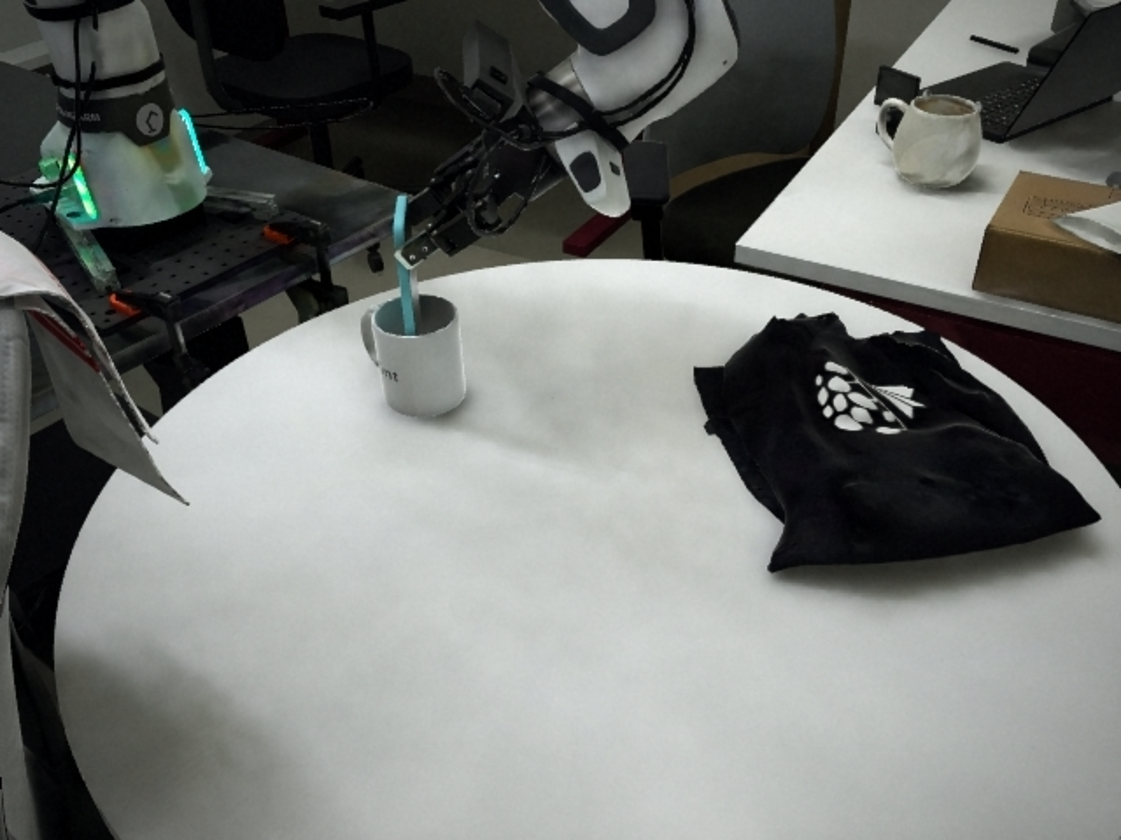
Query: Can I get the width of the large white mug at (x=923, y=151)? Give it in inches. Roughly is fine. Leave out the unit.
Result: 6
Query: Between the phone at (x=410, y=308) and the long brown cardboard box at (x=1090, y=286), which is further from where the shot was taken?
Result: long brown cardboard box
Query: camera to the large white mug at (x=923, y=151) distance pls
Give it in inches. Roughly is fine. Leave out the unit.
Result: 56
